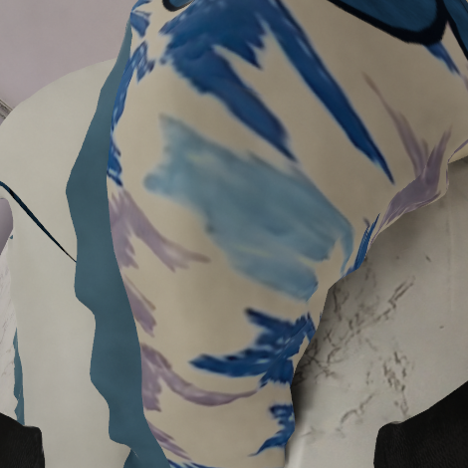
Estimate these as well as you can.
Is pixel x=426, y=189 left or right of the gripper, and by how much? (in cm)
right by 9.0 cm

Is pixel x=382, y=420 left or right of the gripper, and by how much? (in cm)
right by 8.2 cm

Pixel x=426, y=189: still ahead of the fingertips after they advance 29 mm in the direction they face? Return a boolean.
true

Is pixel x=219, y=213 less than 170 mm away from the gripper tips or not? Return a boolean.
true

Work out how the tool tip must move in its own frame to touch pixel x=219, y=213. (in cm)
right by 0.4 cm, up by 5.6 cm and forward by 3.7 cm

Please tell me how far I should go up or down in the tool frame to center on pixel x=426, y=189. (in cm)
up by 6.6 cm

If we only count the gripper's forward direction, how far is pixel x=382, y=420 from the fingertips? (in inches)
2.3 in

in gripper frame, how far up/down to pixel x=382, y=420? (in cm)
down by 3.8 cm

